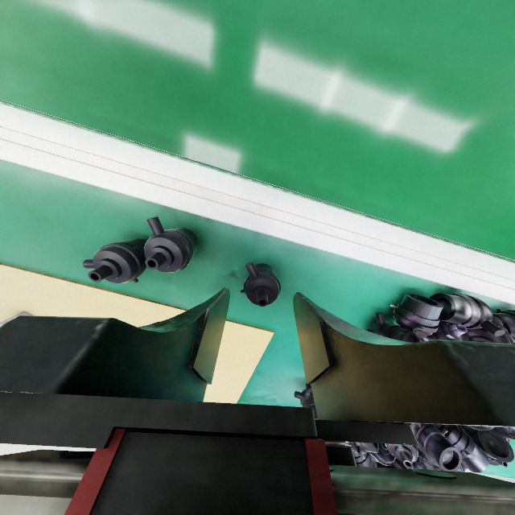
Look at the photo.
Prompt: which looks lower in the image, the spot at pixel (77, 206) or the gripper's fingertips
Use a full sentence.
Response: The gripper's fingertips are lower in the image.

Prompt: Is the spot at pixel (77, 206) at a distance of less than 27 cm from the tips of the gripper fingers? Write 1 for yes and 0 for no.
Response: 1

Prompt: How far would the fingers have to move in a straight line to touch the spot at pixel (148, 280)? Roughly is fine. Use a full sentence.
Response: The spot at pixel (148, 280) sits 13 cm from the gripper's fingertips.

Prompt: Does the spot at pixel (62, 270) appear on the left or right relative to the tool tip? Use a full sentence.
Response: With respect to the fingers, the spot at pixel (62, 270) is located on the left.

